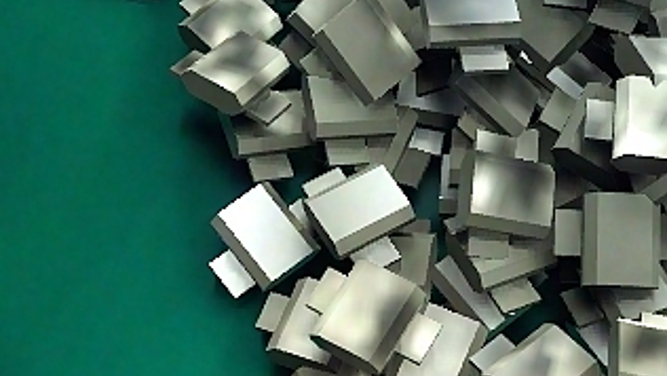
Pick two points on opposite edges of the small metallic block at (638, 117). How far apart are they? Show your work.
Real span ≈ 1.1 cm
Opposite edges: (637, 172), (640, 76)
Span in the image = √((640 - 637)² + (172 - 76)²) = 96 px
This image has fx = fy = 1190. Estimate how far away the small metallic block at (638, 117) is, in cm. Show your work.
Distance from the camera = focal length × real span / span in the image = 1190 × 1.1 / 96 = 13.6 cm
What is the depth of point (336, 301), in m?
0.124
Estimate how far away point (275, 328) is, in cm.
13.6
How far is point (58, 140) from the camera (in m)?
0.149
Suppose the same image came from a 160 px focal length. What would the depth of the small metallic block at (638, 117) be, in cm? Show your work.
Distance from the camera = focal length × real span / span in the image = 160 × 1.1 / 96 = 1.8 cm
